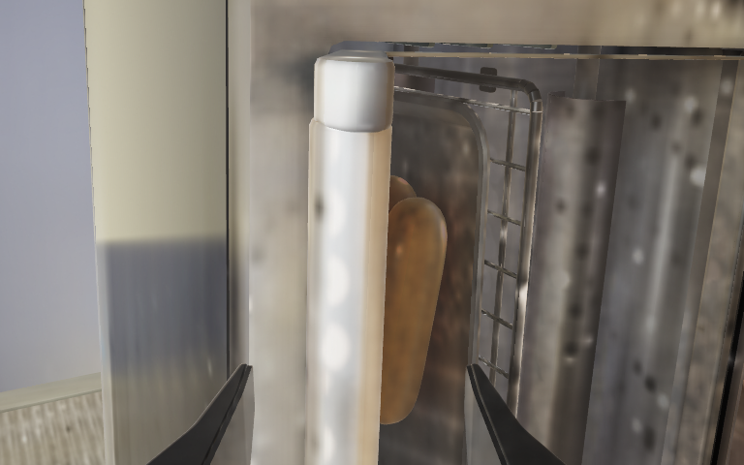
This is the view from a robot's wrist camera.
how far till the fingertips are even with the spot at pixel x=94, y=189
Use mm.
It's 273 mm.
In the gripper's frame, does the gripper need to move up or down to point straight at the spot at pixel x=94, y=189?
Shift down.
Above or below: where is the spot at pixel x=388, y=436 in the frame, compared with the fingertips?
In the frame, the spot at pixel x=388, y=436 is below the fingertips.
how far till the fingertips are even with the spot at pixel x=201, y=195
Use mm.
It's 89 mm.
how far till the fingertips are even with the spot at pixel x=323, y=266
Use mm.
It's 20 mm.
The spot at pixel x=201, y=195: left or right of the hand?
That's left.
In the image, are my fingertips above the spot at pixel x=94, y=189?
No.
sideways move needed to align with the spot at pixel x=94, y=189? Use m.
0.153 m to the left.
